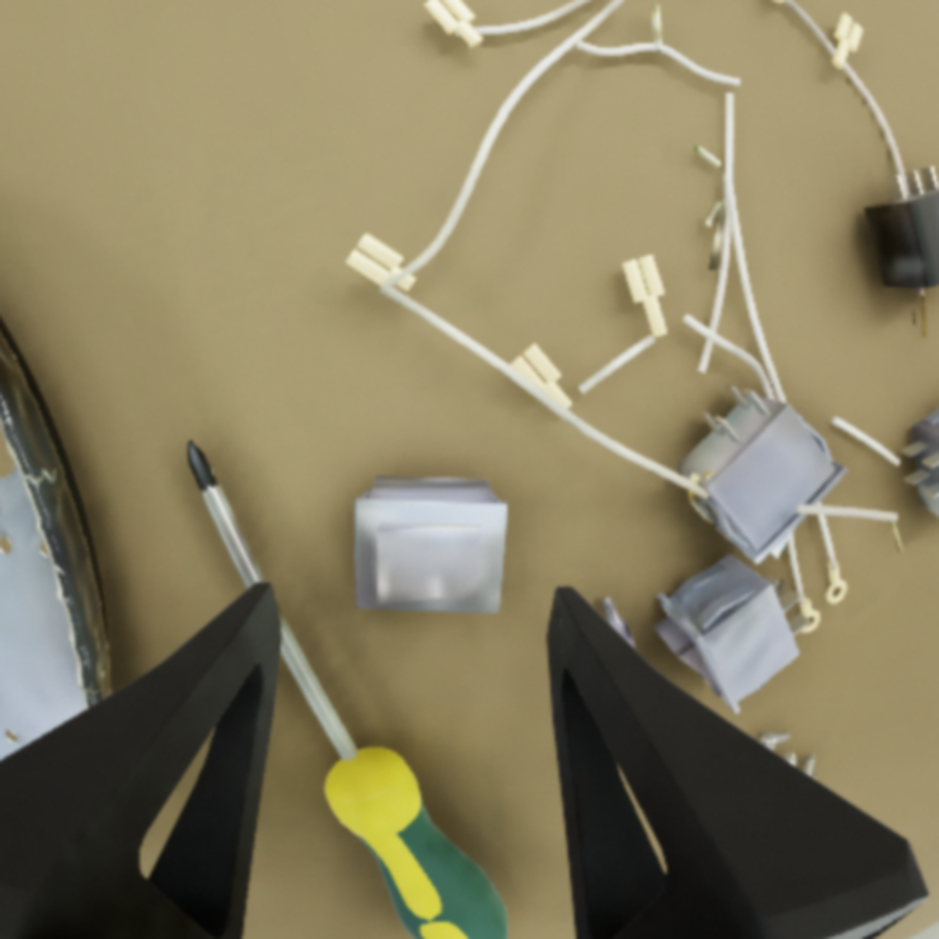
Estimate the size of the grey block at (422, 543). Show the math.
Actual size ≈ 3.0 cm
Opposite edges: (354, 541), (504, 546)
Size in the image = sqrt((504 - 354)^2 + (546 - 541)^2) = 150 px
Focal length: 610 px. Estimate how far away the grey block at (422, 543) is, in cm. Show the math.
Distance from the camera = focal length * actual size / size in the image = 610 * 3.0 / 150 = 12.2 cm
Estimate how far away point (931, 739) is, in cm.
16.3
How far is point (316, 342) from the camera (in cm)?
13.5
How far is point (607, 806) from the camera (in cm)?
8.2
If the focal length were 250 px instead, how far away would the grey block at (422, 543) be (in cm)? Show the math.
Distance from the camera = focal length * actual size / size in the image = 250 * 3.0 / 150 = 5.0 cm
